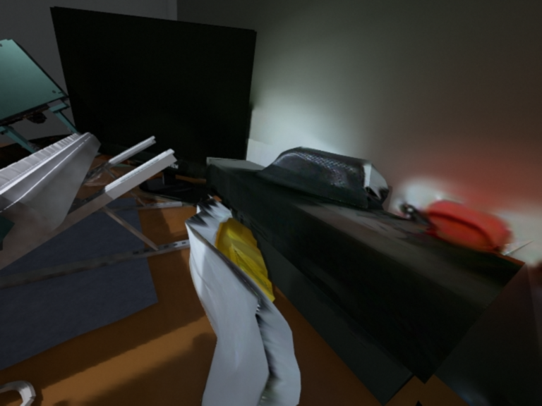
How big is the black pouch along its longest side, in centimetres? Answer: Roughly 14 centimetres.
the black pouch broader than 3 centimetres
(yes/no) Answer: Yes.
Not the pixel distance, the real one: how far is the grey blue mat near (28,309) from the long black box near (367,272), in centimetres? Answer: Roughly 30 centimetres.
